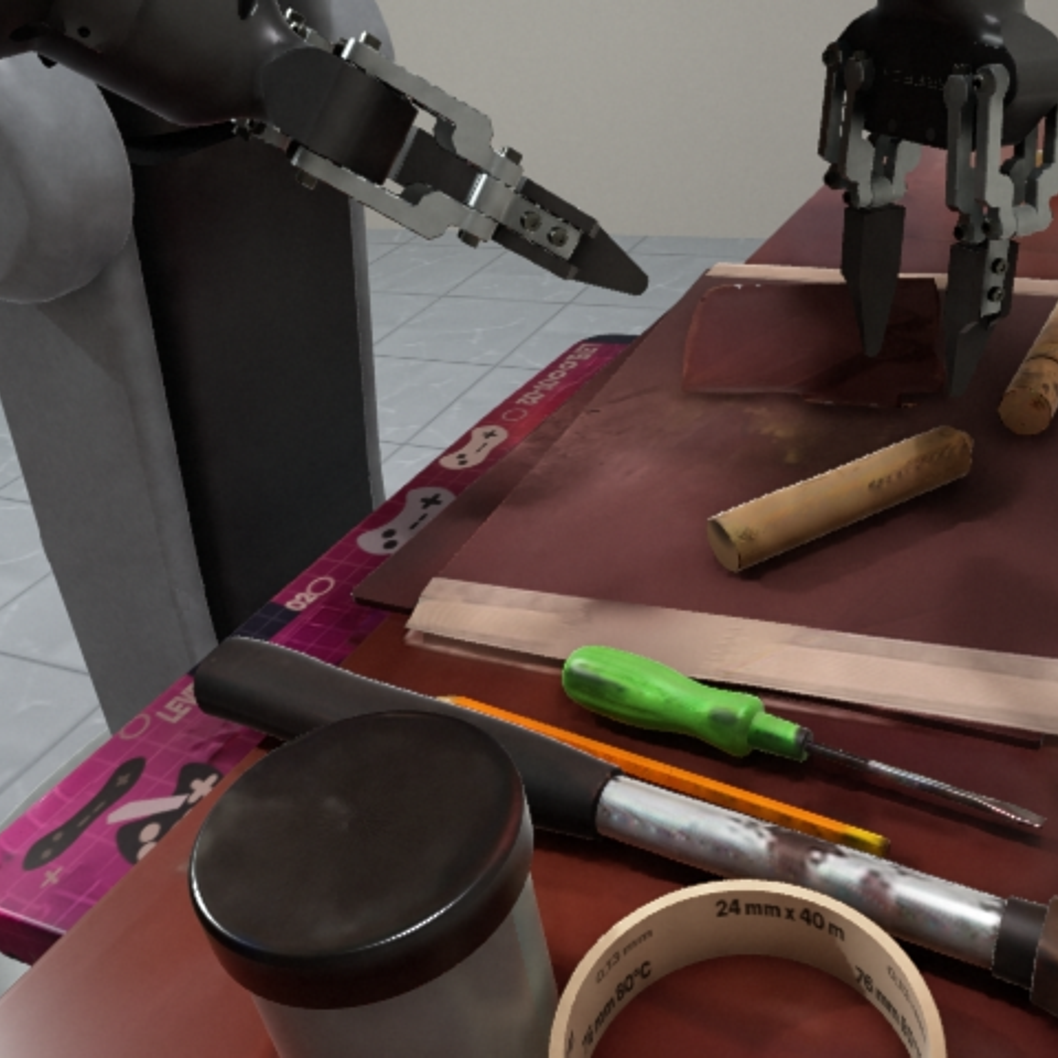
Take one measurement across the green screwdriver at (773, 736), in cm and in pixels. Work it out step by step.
Actual span: about 15.6 cm
Edge pixels: (564, 667), (1042, 826)
Apparent span = sqrt((1042 - 564)^2 + (826 - 667)^2) = 504 px
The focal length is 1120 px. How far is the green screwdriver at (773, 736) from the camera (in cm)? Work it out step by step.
Distance from the camera = focal length * actual span / apparent span = 1120 * 15.6 / 504 = 34.7 cm
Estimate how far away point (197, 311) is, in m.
0.601
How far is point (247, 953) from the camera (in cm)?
21.6
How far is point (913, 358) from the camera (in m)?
0.582
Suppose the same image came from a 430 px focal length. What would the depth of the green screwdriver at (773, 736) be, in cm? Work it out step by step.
Distance from the camera = focal length * actual span / apparent span = 430 * 15.6 / 504 = 13.3 cm
